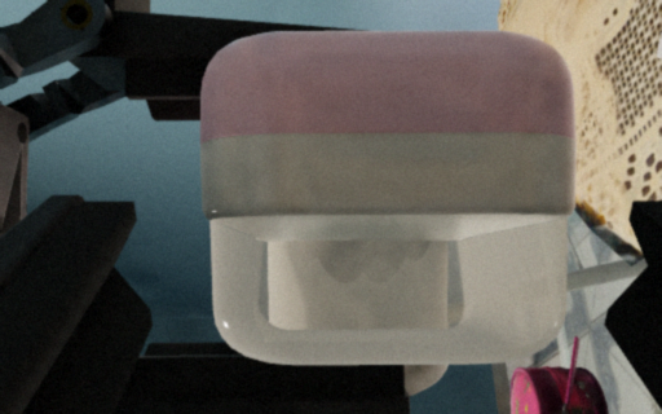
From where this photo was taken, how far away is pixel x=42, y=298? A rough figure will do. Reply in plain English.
In camera coordinates, pixel x=42, y=298 has a depth of 7 cm.
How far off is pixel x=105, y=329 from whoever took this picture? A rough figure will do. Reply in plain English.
The distance from the camera to pixel x=105, y=329 is 8 cm.
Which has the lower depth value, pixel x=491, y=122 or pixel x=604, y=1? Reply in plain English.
Between pixel x=491, y=122 and pixel x=604, y=1, the one that comes first in depth is pixel x=491, y=122.
